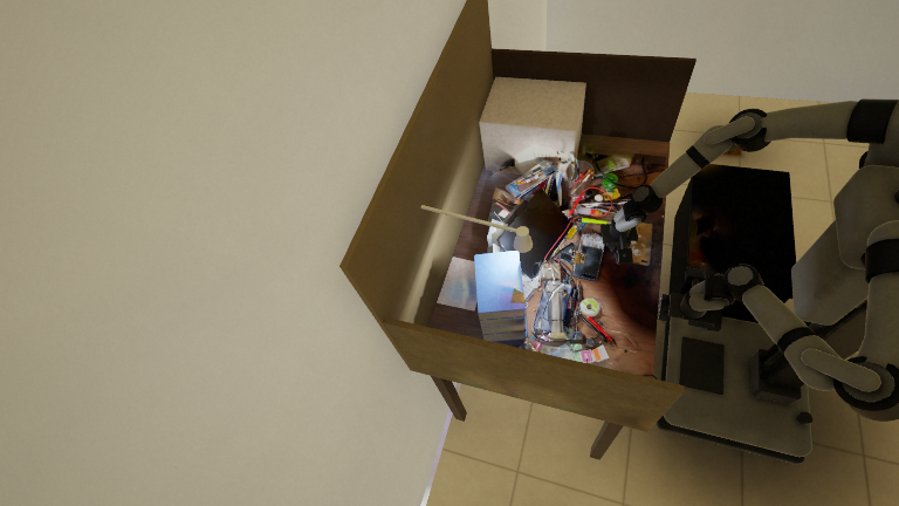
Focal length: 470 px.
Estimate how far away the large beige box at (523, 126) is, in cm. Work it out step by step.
Physical span ≈ 36.4 cm
Edges: (478, 122), (581, 132)
Span in the image = √((581 − 478)² + (132 − 122)²) = 103 px
Distance from the camera = focal length × physical span / span in the image = 470 × 36.4 / 103 = 166.1 cm
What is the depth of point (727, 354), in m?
1.795
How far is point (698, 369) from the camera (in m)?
1.776
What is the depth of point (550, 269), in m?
1.478
